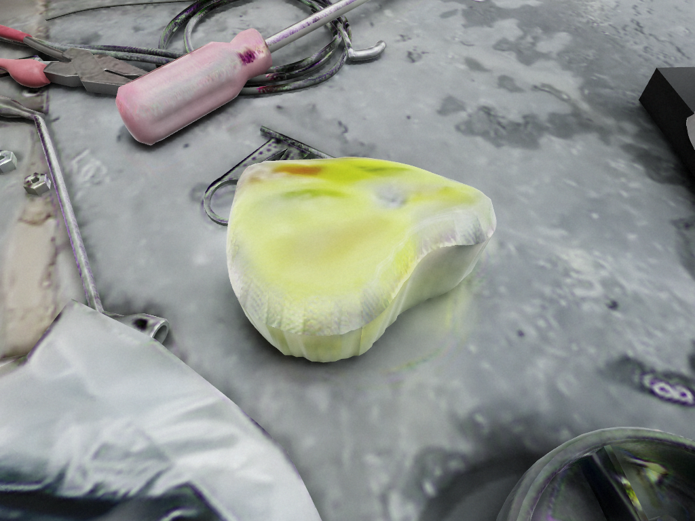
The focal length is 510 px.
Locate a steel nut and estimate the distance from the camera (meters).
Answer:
(37, 184), 0.274 meters

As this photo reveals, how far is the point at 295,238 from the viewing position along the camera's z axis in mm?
204

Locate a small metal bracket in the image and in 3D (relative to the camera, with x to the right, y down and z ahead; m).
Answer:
[294,152], at (-0.031, -0.063, 0.298)

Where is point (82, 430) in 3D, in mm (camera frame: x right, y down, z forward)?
(-95, 61, 181)

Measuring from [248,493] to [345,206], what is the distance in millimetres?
114

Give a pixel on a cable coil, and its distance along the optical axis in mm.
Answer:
(316, 58), 349 mm

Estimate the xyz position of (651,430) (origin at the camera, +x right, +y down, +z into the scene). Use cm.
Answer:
(10.4, 5.8, 17.3)

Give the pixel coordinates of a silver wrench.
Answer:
[12, 106]

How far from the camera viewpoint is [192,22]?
0.382 metres

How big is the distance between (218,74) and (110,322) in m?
0.171

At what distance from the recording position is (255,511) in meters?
0.157

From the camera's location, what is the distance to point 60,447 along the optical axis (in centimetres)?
17.7

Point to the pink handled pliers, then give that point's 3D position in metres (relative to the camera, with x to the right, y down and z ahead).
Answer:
(89, 74), at (-0.168, -0.122, 0.330)

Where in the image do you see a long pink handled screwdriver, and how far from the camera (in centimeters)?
(171, 85), 29.4 centimeters

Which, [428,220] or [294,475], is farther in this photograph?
[428,220]

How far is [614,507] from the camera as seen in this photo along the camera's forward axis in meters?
0.171

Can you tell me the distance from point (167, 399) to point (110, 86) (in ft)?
0.757

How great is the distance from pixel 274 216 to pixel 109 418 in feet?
0.322

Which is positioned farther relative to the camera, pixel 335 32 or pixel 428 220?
pixel 335 32

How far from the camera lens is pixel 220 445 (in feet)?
0.579

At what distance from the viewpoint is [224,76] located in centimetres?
31.2

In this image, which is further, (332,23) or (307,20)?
(332,23)

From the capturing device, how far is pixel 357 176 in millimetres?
232
